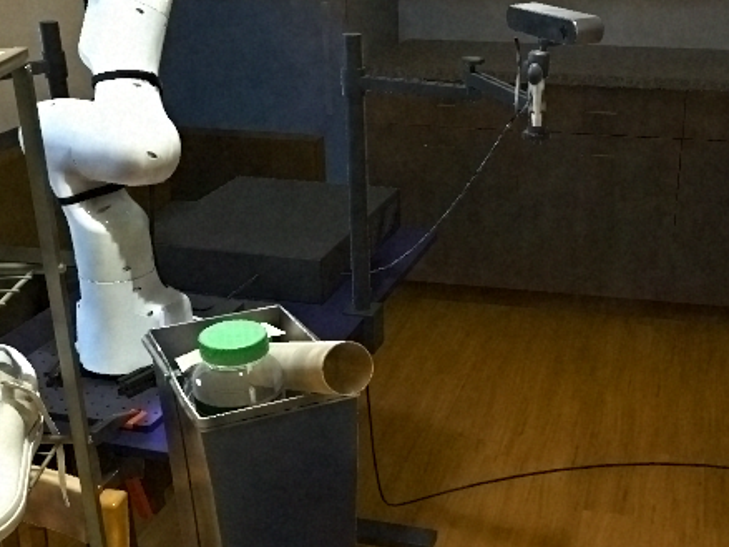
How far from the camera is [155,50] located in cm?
151.7

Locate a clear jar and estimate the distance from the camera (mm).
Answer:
(241, 393), 894 mm

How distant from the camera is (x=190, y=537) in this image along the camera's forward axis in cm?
108.9

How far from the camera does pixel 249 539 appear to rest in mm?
939

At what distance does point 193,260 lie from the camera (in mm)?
1940

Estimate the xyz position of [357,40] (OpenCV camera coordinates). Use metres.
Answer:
(-0.009, -0.368, 1.678)

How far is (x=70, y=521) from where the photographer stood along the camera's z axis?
1.26 metres

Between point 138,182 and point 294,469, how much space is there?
0.67 meters

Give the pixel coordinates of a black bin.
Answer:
[249, 539]

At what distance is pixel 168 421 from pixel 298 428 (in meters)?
0.20

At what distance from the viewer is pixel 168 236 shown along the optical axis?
198.9 centimetres

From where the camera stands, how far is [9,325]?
2.58 m

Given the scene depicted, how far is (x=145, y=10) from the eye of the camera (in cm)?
149.6

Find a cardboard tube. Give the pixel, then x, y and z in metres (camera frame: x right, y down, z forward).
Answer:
(337,364), at (-0.023, 0.083, 0.942)

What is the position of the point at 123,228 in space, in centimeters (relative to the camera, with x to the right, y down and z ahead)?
(-34.2, -6.3, 152.9)
